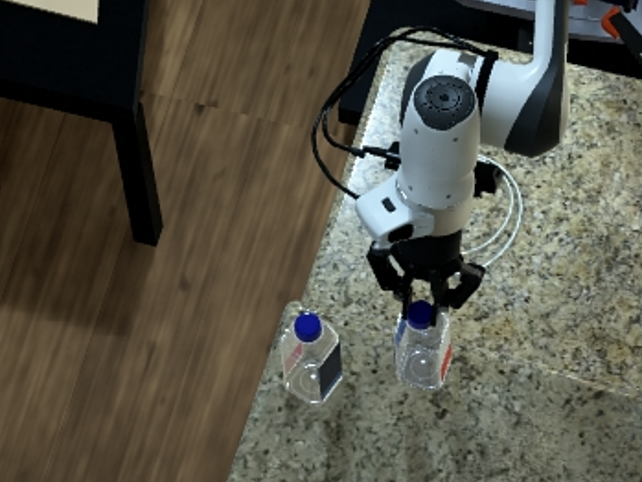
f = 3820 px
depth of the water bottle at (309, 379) 4.56 m
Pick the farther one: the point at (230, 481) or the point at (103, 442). the point at (103, 442)
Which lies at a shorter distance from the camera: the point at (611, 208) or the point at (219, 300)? the point at (611, 208)
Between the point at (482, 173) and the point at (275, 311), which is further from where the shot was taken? the point at (275, 311)
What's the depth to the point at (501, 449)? 4.60 m
